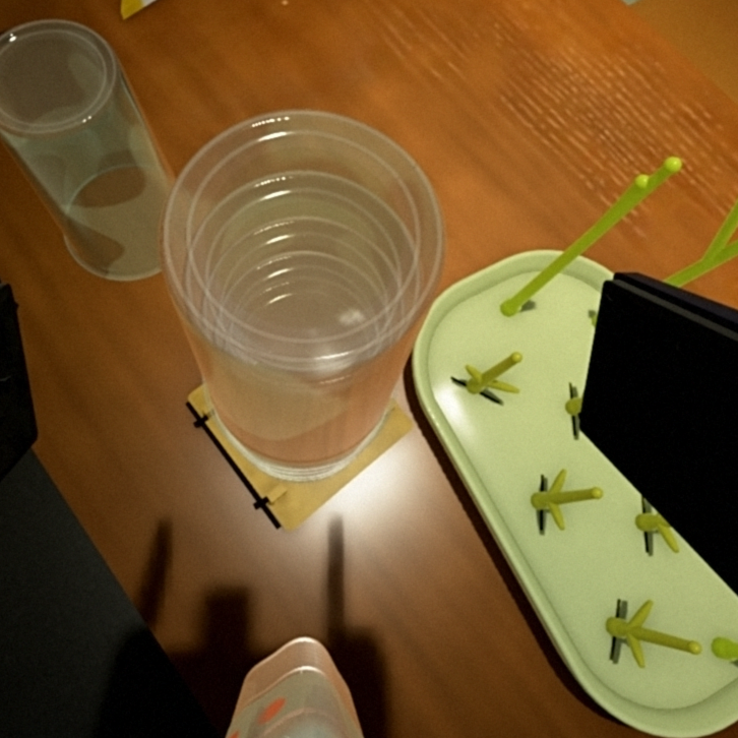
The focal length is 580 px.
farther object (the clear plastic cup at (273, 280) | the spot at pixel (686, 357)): clear plastic cup at (273, 280)
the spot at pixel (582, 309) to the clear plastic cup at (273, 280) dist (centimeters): 32
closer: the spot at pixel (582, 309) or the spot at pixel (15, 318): spot at pixel (15, 318)
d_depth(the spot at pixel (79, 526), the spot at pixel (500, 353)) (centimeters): 19
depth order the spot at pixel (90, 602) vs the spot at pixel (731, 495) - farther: spot at pixel (90, 602)
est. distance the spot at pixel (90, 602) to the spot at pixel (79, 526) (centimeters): 8
